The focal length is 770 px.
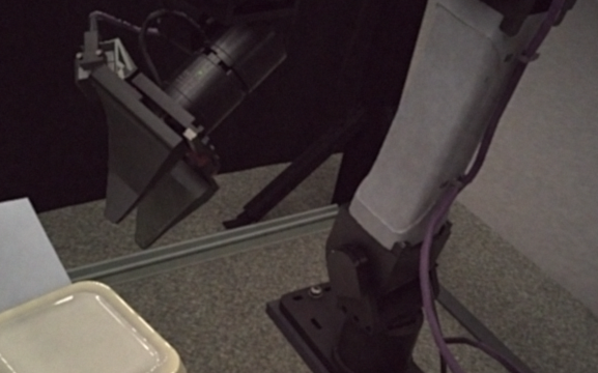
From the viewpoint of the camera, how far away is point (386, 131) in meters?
1.91

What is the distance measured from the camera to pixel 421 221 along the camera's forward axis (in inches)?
21.58

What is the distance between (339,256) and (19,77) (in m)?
1.18

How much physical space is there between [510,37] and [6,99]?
1.33 metres

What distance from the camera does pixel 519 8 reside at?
43.1 centimetres

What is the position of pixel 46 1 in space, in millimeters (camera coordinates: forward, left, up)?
(1507, 493, 361)

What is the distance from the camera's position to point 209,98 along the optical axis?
2.083 ft

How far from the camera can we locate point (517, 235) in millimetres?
2153

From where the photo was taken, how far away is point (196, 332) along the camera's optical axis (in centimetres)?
161.1

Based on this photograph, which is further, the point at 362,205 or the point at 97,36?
the point at 97,36

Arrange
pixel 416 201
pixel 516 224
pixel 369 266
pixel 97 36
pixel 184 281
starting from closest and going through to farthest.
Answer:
pixel 416 201, pixel 369 266, pixel 97 36, pixel 184 281, pixel 516 224

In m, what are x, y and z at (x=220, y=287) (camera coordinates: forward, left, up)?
(1.742, 0.178, -0.228)

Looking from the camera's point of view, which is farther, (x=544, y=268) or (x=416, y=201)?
(x=544, y=268)

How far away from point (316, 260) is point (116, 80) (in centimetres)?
132.3

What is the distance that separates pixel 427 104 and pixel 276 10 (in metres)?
0.20

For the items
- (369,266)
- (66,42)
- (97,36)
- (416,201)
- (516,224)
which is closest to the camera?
(416,201)

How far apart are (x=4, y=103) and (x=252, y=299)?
66.9 cm

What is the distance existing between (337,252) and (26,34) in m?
1.14

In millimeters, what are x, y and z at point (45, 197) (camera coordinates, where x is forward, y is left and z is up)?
(1824, 599, -26)

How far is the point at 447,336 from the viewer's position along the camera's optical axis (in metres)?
1.74

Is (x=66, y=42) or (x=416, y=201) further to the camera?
(x=66, y=42)

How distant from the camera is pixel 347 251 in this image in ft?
1.89

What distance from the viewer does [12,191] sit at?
1.74 metres
